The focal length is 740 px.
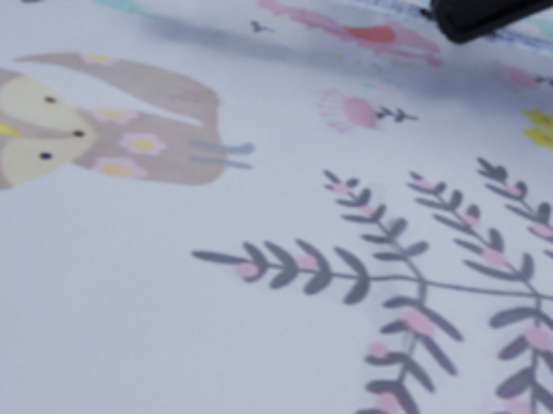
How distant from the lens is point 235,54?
0.214m

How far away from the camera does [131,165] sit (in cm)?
15.7

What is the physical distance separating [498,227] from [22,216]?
9.6cm

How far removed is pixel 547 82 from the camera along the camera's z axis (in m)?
0.250

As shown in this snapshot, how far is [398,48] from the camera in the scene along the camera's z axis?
9.70 inches

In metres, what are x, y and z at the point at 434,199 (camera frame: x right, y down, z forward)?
(0.037, -0.002, 0.167)

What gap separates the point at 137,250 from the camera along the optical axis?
13.5 centimetres

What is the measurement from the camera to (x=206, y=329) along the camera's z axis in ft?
0.396

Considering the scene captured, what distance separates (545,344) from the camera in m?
0.129

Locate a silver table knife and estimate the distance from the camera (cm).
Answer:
(359, 3), 20.2 cm

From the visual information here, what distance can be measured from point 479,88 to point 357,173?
0.273 ft

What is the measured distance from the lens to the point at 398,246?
14.7 centimetres

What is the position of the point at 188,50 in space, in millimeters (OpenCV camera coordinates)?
(-23, -43, 210)
